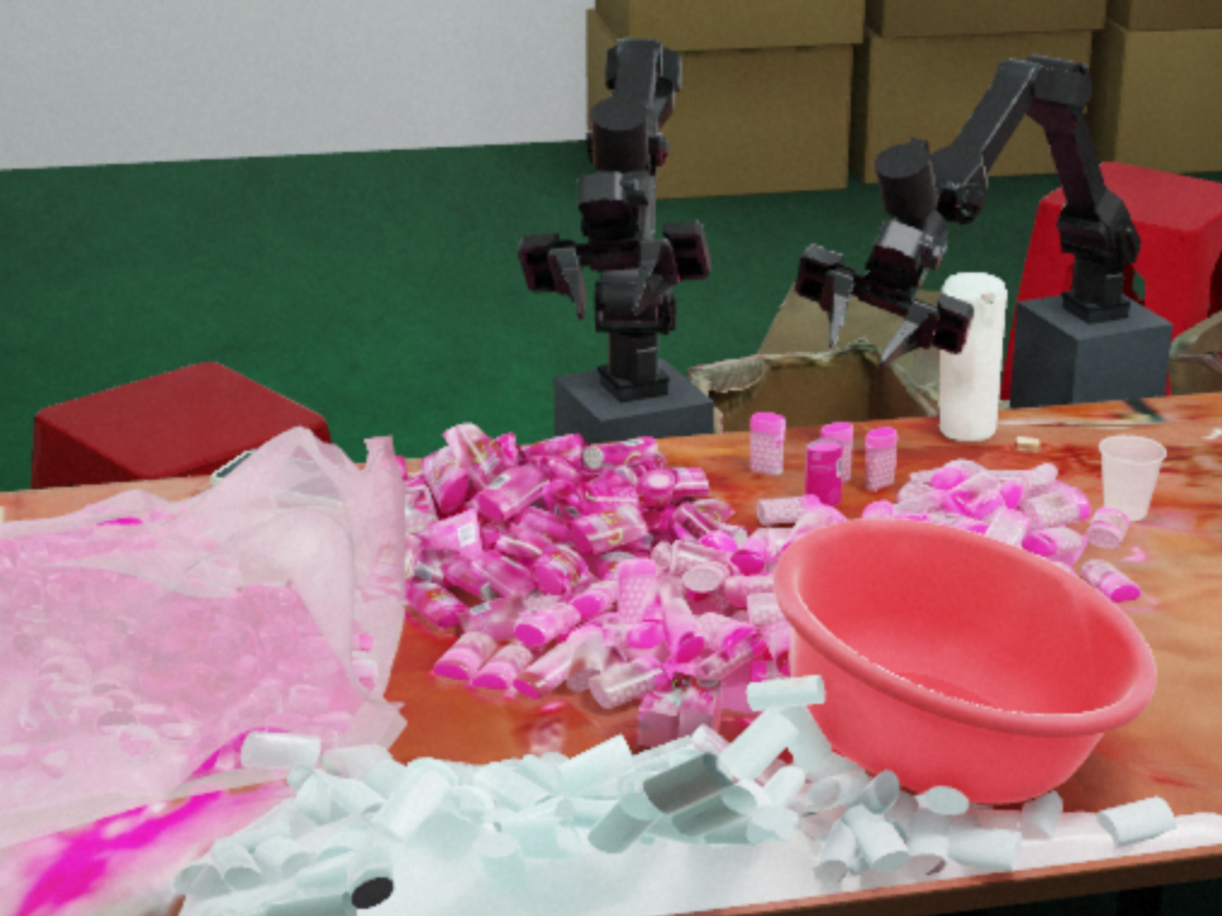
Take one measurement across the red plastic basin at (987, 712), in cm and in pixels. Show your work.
Real span ~ 29.6 cm
Opposite edges: (773, 591), (1115, 728)
Span in pixels = sqrt((1115 - 773)**2 + (728 - 591)**2) = 368 px
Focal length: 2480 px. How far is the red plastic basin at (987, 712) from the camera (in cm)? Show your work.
Distance = focal length * real span / span in pixels = 2480 * 29.6 / 368 = 199.5 cm
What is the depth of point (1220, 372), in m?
3.951
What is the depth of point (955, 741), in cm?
196.7
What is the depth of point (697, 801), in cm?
180.5
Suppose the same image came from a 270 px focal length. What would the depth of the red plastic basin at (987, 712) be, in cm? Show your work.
Distance = focal length * real span / span in pixels = 270 * 29.6 / 368 = 21.7 cm
